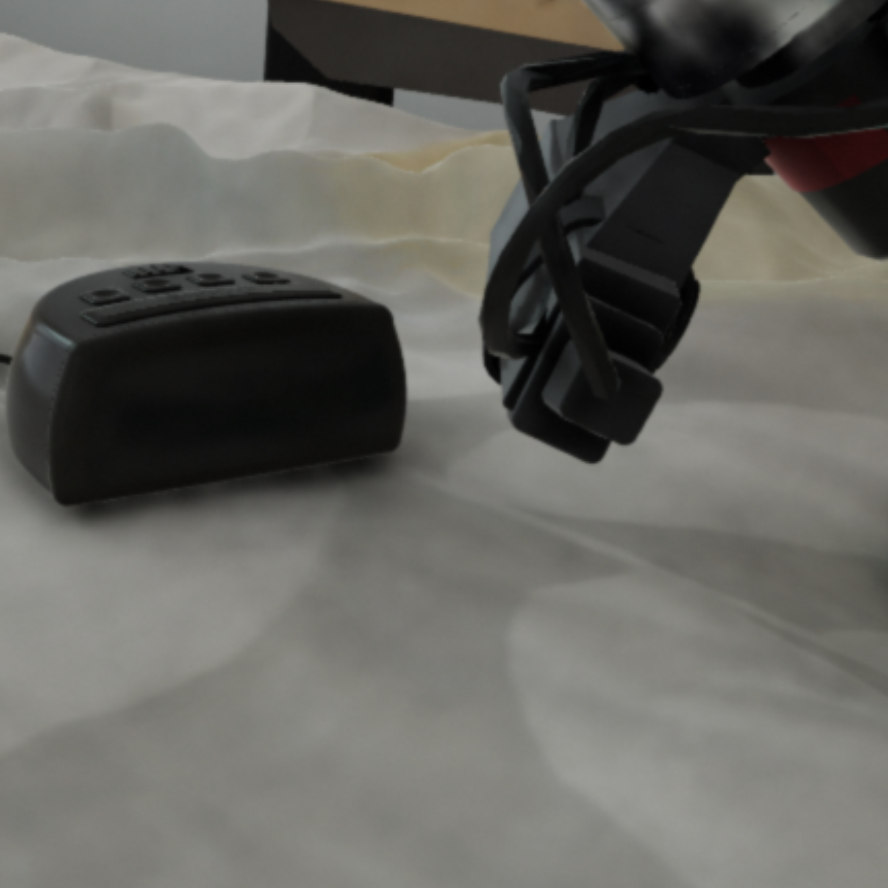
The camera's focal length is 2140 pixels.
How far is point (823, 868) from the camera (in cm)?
38.3
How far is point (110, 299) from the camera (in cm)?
52.9
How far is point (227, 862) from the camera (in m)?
0.412
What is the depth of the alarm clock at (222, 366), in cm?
54.0
